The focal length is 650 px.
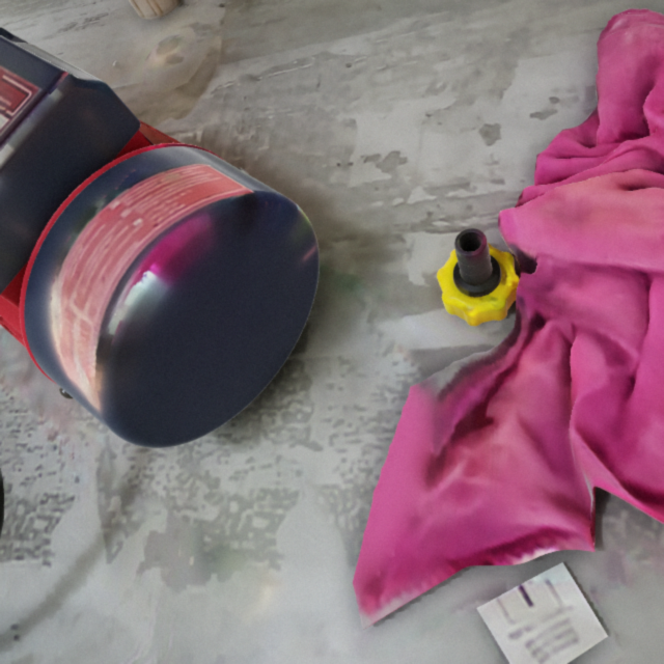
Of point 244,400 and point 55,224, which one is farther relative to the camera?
point 244,400

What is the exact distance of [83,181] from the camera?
235 mm

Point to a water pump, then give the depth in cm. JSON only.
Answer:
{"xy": [159, 338], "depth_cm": 23.2}

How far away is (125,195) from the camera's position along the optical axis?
228mm

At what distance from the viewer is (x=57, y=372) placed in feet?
0.796

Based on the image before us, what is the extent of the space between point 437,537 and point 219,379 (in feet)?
0.363

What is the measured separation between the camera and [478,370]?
11.09 inches

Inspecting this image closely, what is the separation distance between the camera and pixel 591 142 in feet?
1.031

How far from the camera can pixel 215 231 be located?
22.6 centimetres

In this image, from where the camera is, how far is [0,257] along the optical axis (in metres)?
0.225

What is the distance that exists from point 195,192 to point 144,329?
5.1 centimetres

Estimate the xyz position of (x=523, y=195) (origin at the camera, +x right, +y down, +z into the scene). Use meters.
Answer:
(0.090, -0.064, 0.304)

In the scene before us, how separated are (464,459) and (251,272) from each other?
11.5cm

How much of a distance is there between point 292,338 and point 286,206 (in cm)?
7.5

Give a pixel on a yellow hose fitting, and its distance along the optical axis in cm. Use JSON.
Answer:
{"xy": [485, 270], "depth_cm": 27.6}

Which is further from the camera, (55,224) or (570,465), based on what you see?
(570,465)

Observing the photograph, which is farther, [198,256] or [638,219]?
[638,219]

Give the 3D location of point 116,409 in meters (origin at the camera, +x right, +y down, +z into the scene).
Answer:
(-0.077, 0.028, 0.233)

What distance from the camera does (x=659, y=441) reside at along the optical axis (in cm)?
23.6
